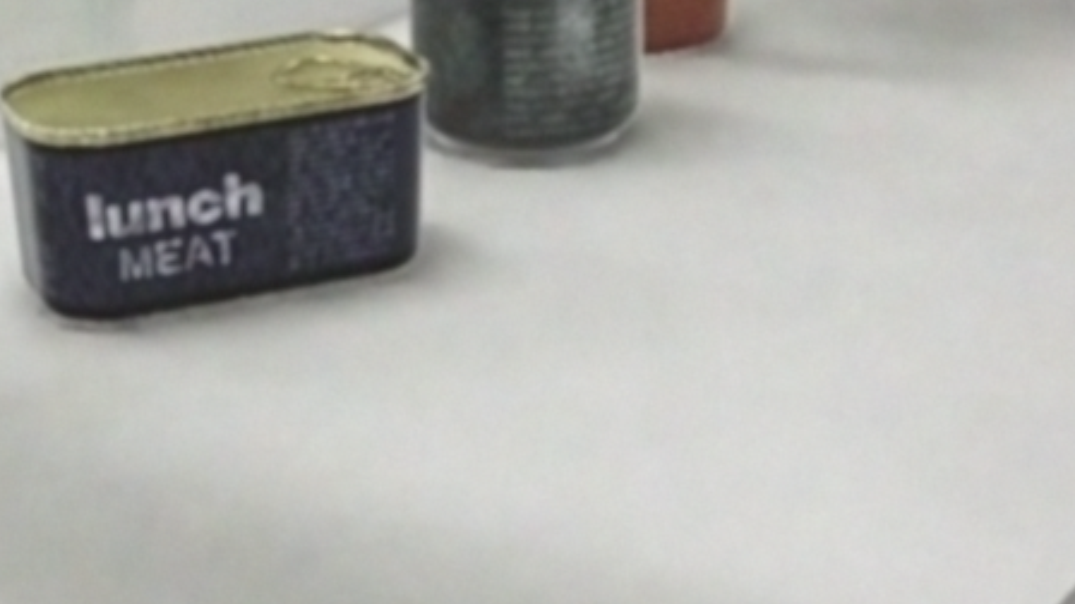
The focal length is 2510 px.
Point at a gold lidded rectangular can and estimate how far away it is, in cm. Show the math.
Location: (152, 137)
Opposite edges: (12, 206), (424, 147)
Apparent span = √((424 - 12)² + (206 - 147)²) = 416 px
Physical span ≈ 9.9 cm
Depth = focal length × physical span / apparent span = 2510 × 9.9 / 416 = 59.7 cm
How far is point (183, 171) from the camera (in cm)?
57.9
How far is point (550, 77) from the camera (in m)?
0.677
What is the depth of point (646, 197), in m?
0.658
